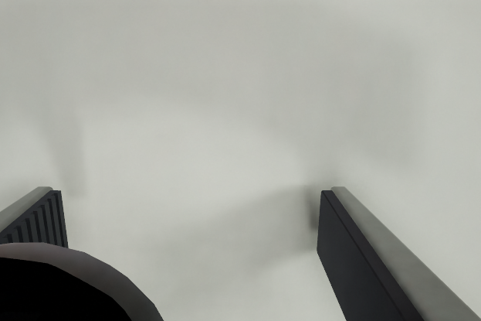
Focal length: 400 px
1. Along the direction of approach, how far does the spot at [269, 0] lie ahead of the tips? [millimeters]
approx. 13 mm
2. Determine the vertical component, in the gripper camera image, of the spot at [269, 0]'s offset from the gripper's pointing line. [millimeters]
63 mm up
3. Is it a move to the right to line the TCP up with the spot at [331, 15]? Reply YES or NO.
YES
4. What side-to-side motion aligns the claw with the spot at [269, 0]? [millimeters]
24 mm right
